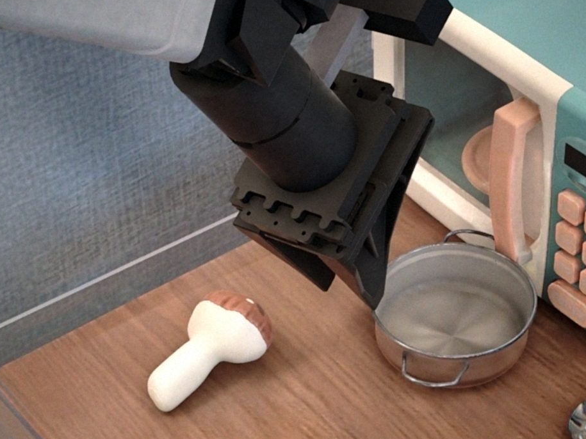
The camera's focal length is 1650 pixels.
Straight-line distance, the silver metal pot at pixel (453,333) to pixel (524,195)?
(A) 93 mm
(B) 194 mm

(A)

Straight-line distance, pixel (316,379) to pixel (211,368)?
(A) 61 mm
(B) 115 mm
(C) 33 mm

(A)

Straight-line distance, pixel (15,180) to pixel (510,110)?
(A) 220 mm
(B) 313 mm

(B)

